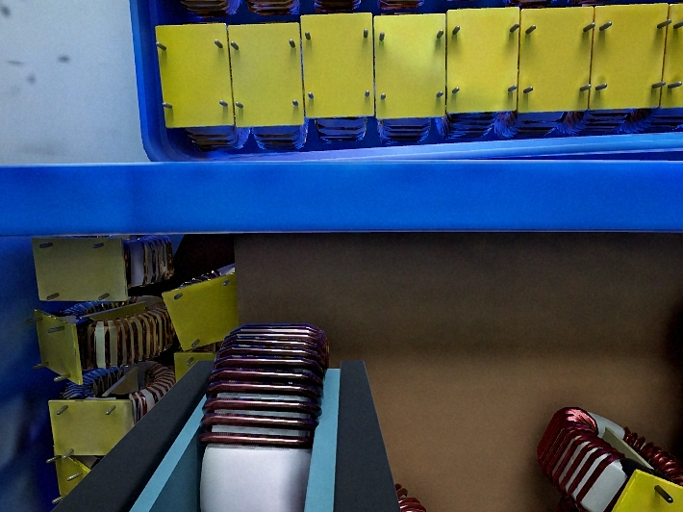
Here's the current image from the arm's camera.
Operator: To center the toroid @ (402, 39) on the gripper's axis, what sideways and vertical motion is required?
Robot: right 2.6 cm and up 8.0 cm
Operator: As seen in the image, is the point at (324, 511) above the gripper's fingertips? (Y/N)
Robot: N
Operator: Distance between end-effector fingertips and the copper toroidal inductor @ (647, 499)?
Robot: ~7.5 cm
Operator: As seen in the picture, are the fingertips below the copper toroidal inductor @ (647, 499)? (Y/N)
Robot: N
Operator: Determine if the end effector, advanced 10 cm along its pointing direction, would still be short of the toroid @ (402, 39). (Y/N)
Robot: N
